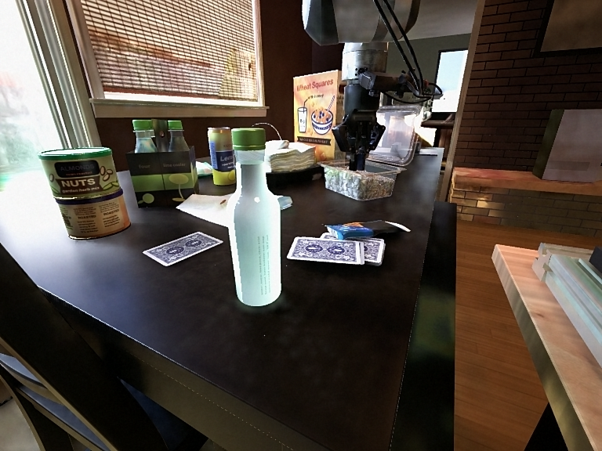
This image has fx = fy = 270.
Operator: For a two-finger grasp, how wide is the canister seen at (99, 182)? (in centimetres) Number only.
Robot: 5.6
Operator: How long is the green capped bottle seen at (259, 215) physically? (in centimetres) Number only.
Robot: 14.4
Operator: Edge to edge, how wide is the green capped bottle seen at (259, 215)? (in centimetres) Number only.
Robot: 4.5
